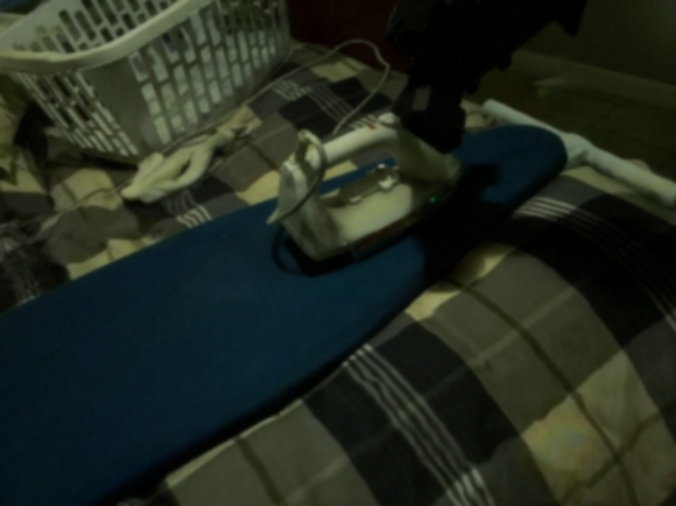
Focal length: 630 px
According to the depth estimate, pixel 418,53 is 58.9 centimeters from the camera.
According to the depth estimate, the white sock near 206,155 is 101.9 centimeters from the camera.
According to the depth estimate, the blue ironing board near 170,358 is 67.2 centimeters from the camera.
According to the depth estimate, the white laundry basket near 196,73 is 142.4 centimeters from the camera.
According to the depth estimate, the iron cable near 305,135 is 66.0 centimeters from the camera.
